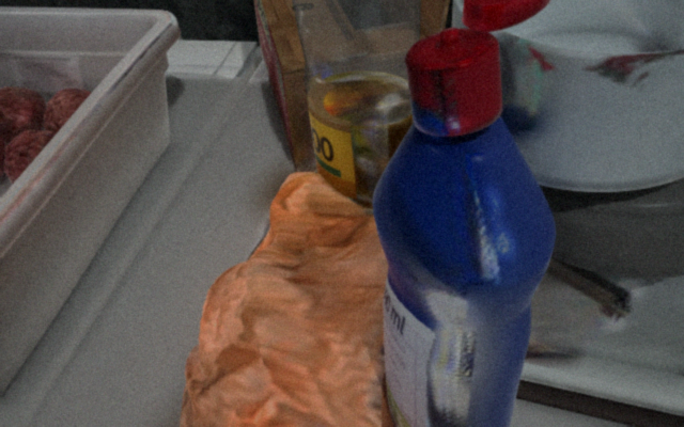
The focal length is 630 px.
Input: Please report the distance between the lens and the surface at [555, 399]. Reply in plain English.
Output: I'd estimate 15.7 inches.
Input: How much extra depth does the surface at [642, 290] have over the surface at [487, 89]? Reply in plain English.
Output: The surface at [642, 290] is farther by 5.1 inches.
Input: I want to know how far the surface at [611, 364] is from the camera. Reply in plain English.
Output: Close to 15.4 inches.
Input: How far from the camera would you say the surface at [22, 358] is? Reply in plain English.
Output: 18.5 inches from the camera.
